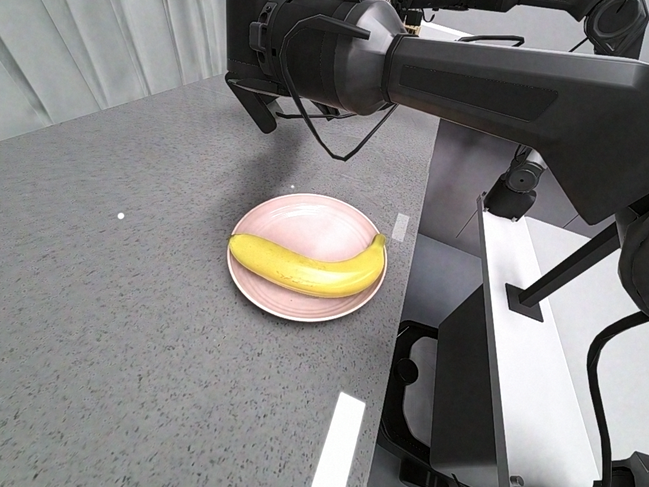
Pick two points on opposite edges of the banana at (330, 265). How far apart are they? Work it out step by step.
Physical span ≈ 15.2 cm
Edges: (243, 265), (383, 265)
Span in the image = 383 − 243 = 140 px
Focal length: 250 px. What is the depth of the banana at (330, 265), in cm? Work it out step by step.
Distance from the camera = focal length × physical span ÷ span in the image = 250 × 15.2 ÷ 140 = 27.1 cm
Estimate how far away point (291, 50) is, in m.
0.142
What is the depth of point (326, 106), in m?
0.330
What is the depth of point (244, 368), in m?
0.231
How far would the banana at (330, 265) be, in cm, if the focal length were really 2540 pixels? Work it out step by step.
Distance from the camera = focal length × physical span ÷ span in the image = 2540 × 15.2 ÷ 140 = 275.8 cm
